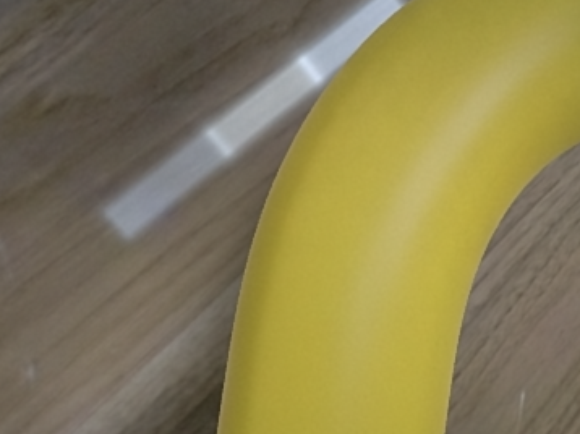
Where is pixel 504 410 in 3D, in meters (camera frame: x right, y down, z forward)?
(0.077, 0.069, 0.173)

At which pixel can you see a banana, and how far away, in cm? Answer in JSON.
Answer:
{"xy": [365, 217], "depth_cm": 6.1}

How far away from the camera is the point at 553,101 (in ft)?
0.204

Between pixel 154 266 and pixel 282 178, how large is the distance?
0.308 feet

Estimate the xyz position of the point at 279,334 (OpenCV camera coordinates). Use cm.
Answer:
(-0.1, 1.5, 6.2)

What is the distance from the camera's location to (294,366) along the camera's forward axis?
0.199ft

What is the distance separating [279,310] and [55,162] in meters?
0.112

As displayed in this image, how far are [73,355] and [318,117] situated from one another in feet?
0.385

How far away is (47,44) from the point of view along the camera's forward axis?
0.486 feet

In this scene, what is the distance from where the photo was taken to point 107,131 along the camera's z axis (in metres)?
0.151

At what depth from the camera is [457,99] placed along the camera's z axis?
61mm

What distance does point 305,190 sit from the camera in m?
0.064

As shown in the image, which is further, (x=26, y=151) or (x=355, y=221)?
(x=26, y=151)

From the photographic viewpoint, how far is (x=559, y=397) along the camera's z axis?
176 millimetres

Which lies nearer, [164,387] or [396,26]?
[396,26]

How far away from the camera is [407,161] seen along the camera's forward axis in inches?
2.40

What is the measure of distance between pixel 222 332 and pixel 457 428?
8.9cm
